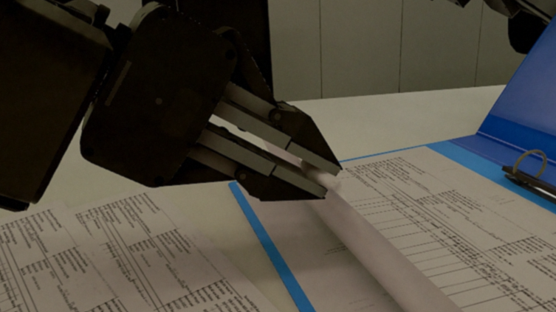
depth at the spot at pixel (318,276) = 29.5 cm
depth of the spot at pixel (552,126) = 44.4 cm
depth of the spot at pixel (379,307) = 26.7 cm
